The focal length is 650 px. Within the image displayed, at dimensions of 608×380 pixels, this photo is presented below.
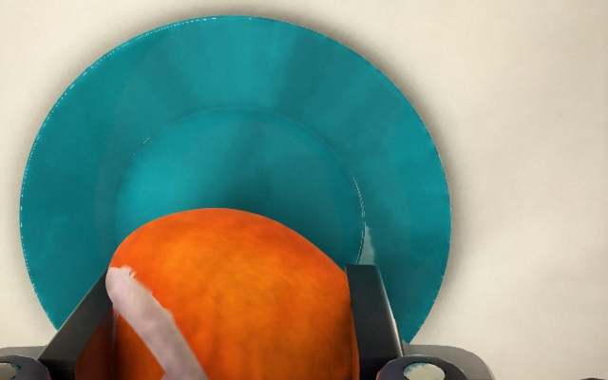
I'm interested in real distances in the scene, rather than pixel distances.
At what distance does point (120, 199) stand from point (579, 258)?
0.11 meters

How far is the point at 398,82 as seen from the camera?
0.15 m

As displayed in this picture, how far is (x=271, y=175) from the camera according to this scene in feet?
0.50

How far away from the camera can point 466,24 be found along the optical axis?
5.75 inches

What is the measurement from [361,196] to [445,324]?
0.04m

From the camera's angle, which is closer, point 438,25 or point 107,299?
point 107,299

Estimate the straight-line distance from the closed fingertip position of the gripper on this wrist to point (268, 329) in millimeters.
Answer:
35

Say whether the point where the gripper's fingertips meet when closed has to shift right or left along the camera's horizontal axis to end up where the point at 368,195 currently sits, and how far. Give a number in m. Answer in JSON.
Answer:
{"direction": "right", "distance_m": 0.027}

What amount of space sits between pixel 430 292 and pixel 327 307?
0.06m

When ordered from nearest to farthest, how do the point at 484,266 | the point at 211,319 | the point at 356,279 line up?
the point at 211,319, the point at 356,279, the point at 484,266

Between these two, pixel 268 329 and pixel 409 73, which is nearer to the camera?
pixel 268 329

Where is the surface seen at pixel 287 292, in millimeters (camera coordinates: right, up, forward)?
(-3, -15, 98)

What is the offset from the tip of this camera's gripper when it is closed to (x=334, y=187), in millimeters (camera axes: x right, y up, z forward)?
(19, 25, 25)

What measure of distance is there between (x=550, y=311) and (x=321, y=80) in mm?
84

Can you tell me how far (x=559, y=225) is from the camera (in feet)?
0.52

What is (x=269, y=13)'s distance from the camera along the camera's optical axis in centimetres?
14.5

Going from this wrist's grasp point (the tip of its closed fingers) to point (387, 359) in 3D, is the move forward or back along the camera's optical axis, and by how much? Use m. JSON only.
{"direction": "back", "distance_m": 0.039}

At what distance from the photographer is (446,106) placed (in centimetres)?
15.1

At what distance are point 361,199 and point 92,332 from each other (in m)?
0.08

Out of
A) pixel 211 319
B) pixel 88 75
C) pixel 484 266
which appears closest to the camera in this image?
pixel 211 319

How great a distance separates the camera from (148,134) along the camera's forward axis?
14.9cm

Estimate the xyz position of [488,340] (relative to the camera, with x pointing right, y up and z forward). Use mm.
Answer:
(48, -39, 168)

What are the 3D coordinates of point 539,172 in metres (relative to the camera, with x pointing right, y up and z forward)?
(0.056, 0.004, 0.156)

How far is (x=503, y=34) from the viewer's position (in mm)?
147

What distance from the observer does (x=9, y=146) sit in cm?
15.2
